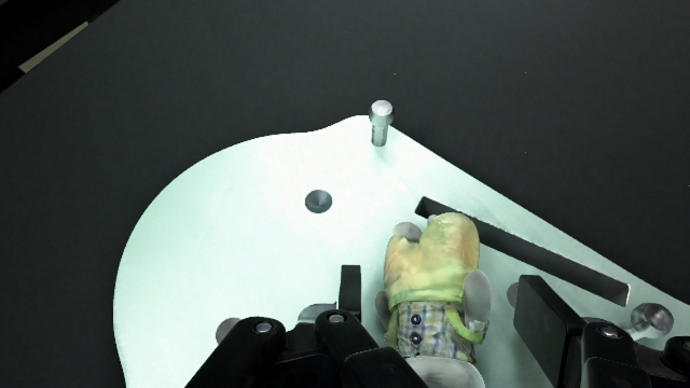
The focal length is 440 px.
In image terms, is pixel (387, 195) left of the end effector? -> Yes
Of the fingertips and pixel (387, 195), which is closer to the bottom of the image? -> The fingertips are nearer the bottom of the image than pixel (387, 195).
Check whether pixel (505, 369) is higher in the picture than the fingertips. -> No.
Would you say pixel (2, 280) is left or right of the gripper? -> Left, I think.
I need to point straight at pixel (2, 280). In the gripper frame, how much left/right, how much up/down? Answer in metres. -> The gripper should go 0.201 m left and 0.016 m down.
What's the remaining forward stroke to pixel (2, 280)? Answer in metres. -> Roughly 0.035 m ahead of the tips.
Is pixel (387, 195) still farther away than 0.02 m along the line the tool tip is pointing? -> Yes
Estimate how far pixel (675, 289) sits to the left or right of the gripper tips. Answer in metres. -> 0.121 m right, approximately.
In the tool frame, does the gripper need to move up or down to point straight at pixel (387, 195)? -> You'd move up.
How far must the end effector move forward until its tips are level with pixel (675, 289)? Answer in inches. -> Approx. 1.5 in.
